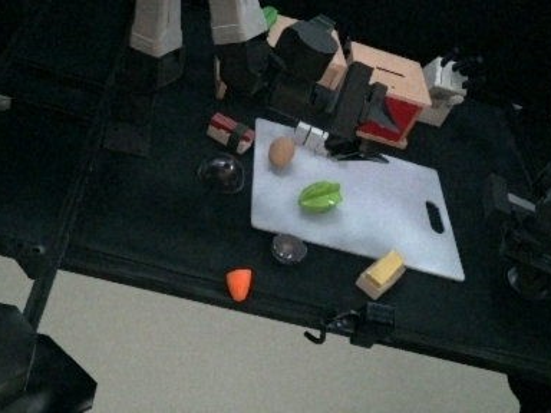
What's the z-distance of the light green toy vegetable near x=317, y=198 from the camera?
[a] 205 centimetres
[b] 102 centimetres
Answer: [b]
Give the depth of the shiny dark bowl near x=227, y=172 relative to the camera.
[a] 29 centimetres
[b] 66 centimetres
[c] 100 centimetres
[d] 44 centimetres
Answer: [c]
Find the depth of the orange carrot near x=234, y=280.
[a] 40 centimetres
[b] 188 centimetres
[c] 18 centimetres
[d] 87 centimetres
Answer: [d]
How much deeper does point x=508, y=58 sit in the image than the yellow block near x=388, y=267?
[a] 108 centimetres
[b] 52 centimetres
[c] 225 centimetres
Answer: [b]
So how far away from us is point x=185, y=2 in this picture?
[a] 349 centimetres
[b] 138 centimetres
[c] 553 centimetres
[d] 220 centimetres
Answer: [b]
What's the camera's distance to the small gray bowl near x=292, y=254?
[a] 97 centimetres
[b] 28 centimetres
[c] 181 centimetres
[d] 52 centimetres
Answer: [a]
